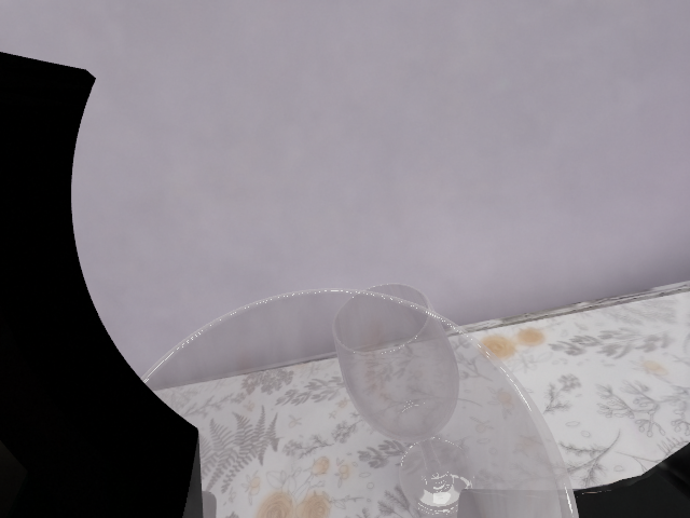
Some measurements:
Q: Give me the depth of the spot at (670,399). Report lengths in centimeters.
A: Somewhere near 28.9 cm.
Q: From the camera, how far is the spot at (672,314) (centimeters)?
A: The camera is 35.4 cm from the spot at (672,314).
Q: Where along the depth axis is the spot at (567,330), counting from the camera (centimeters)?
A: That's 37.8 cm.
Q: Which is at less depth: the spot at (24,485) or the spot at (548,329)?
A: The spot at (24,485) is the nearer one.
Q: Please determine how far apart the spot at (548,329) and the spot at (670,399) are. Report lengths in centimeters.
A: 11.6 cm or so.
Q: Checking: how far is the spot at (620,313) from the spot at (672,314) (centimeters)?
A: About 4.3 cm, straight-line.
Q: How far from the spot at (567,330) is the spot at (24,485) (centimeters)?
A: Roughly 45.8 cm in a straight line.
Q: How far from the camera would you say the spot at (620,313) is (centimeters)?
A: Looks like 37.4 cm.
